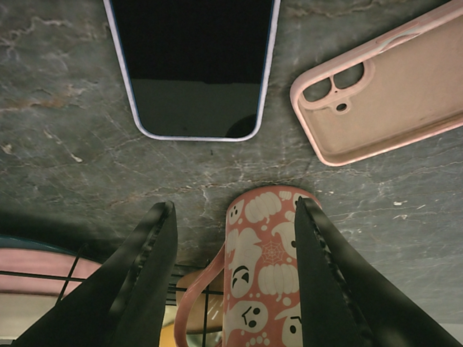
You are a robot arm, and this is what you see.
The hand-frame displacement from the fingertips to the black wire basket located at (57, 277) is 5.6 inches to the left, 4.2 inches down and 3.4 inches forward.
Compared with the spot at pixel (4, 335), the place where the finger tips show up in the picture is higher.
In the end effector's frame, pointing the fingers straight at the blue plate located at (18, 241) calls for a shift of 7.1 inches to the left and 3.3 inches down.
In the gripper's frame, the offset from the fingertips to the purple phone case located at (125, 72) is 2.2 inches to the left, 2.0 inches up and 2.6 inches forward.
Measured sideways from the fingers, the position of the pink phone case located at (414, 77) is 3.9 inches to the right.
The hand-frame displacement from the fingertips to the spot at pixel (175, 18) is 1.1 inches to the left, 2.9 inches up and 2.3 inches forward.
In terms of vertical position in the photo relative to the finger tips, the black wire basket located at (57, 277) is further down.
